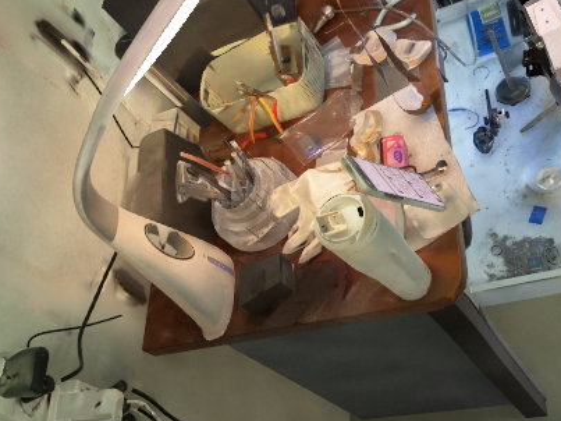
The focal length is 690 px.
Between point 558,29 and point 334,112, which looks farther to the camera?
point 334,112

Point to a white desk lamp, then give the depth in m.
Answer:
(177, 269), 1.059 m

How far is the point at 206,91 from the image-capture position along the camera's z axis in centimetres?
132.6

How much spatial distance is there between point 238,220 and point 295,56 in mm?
320

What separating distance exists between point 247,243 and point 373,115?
12.24 inches

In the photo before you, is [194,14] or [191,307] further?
[194,14]

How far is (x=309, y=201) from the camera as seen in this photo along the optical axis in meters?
1.14

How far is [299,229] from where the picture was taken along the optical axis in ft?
3.71

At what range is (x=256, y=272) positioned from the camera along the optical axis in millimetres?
1109

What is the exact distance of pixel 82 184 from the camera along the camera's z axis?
2.977 ft

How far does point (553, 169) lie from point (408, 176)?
0.43 meters

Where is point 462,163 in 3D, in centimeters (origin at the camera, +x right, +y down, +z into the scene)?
(37.3, -9.5, 139.6)

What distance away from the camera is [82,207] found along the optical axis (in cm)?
92.2

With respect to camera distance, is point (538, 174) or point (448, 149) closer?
point (448, 149)

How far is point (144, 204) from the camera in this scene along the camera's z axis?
3.981 ft

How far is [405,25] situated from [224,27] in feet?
1.12

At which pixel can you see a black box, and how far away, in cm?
[265,283], 109.0 cm

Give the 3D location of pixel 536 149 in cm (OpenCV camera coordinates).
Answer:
(50.0, -11.8, 132.8)

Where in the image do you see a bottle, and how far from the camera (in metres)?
(393, 258), 0.897 metres

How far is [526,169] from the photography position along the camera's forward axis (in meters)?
1.32
